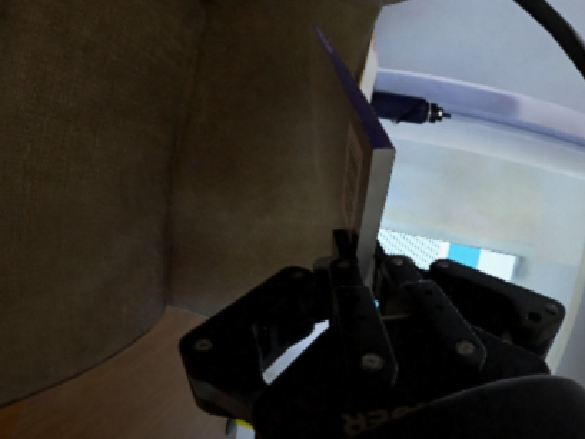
(1) Checking: how far is the blue booklet near (358, 178) from my camera right now, in cm? Just the number.
Solution: 12.4
(2) is point (525, 292) behind the dark blue water bottle near (405, 112) depth-wise
Solution: No.
(3) How far off is point (434, 36) from whoever took this picture, in cm? Just the number.
Solution: 115.0
(4) Guess how far point (504, 140) is from the lens. Give it in cm. Just the number.
Solution: 163.2
(5) i need the depth for point (545, 318)
Give it in cm. Just the number.
Solution: 8.0
(6) Length of the straight line joining point (434, 36) and the dark blue water bottle near (405, 112), in cm? Just the number.
Solution: 56.9
(7) Tell me if point (421, 102) is nearer to the camera than 49 centimetres.
Solution: No.
(8) If you measured straight from point (504, 140) to point (421, 102) with a ruler, what would you get, in cm? Just the number.
Solution: 112.8
